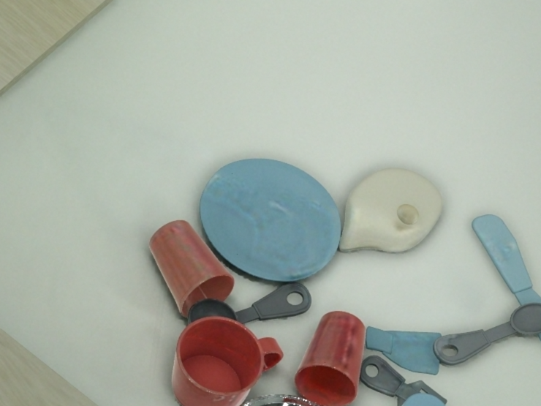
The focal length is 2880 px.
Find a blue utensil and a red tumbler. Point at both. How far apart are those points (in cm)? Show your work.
Blue utensil: pixel (415, 351), depth ~ 195.6 cm
Red tumbler: pixel (336, 369), depth ~ 188.3 cm
Offset in the image plane ~ 5.3 cm
Depth offset = 195.6 - 188.3 = 7.3 cm
Straight-line distance = sqrt(offset in the image plane**2 + depth offset**2) = sqrt(5.3**2 + 7.3**2) = 9.0 cm
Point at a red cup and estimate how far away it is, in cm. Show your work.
Position in the image: (213, 355)
Edges: (179, 402), (247, 328)
Size in pixels = sqrt((247 - 179)**2 + (402 - 328)**2) = 100 px
Physical size ~ 6.5 cm
Depth = focal length * physical size / size in pixels = 2880 * 6.5 / 100 = 187.2 cm
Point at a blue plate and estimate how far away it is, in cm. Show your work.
Position in the image: (281, 235)
Edges: (205, 186), (335, 252)
Size in pixels = sqrt((335 - 205)**2 + (252 - 186)**2) = 146 px
Physical size ~ 10.0 cm
Depth = focal length * physical size / size in pixels = 2880 * 10.0 / 146 = 197.3 cm
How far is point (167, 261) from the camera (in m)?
1.909
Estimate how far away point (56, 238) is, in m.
1.927
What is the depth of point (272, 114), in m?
2.035
